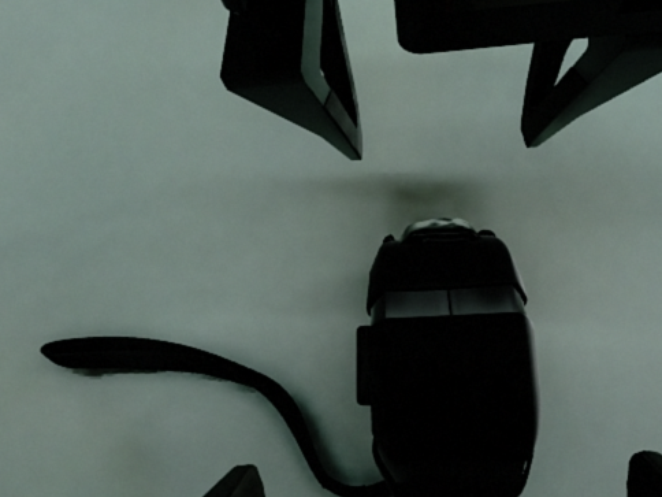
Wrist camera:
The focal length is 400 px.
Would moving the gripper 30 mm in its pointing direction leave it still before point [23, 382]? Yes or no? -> yes
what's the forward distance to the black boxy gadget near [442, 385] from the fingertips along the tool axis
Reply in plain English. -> About 9 mm along the axis.
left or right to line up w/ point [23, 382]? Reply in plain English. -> Confirmed: left.
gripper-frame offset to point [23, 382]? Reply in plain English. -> You'd move 182 mm to the left, 45 mm down and 76 mm forward.
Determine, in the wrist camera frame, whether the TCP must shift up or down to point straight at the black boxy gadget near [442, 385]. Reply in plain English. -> Up, as the camera sees it.
